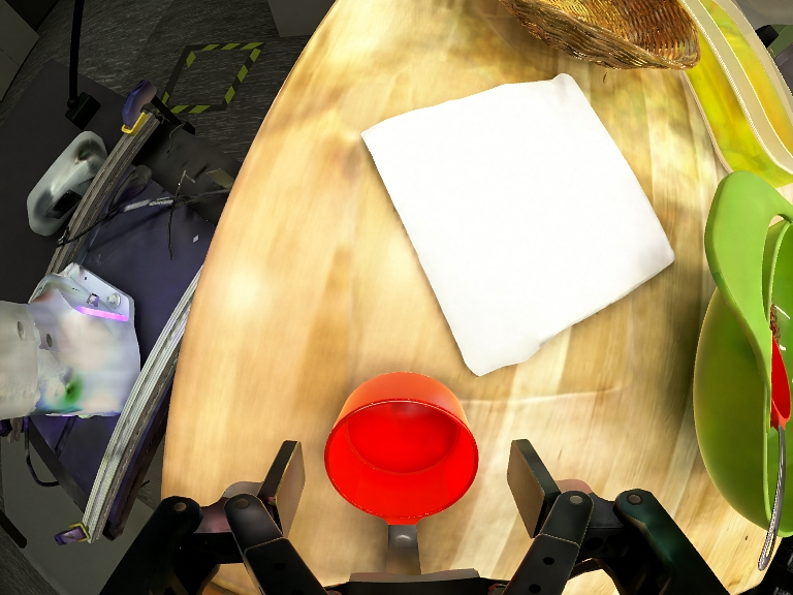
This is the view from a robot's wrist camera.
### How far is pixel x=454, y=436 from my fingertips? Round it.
The fingertips are 0.03 m from pixel x=454, y=436.

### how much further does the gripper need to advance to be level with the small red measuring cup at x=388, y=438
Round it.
About 0.02 m along the axis.

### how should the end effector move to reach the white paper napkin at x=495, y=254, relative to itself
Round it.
0.05 m right, 0.08 m up and 0.05 m forward, relative to the hand.

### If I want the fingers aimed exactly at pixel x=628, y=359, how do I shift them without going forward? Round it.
Needs 0.13 m right and 0.02 m up to point at pixel x=628, y=359.

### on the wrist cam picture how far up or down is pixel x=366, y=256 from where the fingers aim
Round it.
Pixel x=366, y=256 is 0.08 m up.

